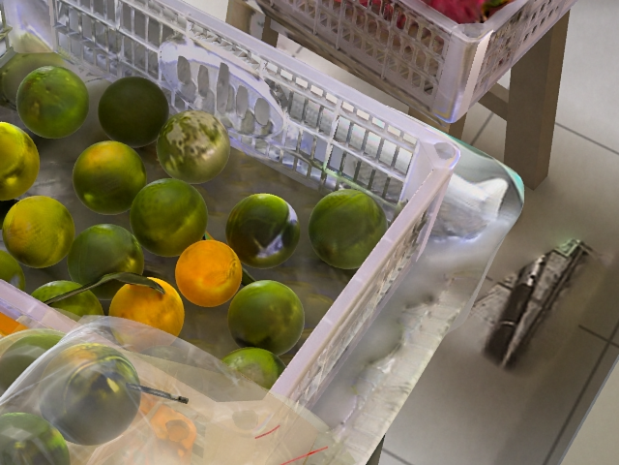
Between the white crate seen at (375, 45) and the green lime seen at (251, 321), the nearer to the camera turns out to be the green lime.
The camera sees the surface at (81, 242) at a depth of 1.076 m.
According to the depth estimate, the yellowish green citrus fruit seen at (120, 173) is 1.108 m from the camera.
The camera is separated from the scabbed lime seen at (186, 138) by 1.131 m.
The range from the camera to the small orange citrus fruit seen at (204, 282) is 1.072 m.
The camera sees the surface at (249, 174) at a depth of 1.183 m.
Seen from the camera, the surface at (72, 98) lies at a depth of 1.150 m.
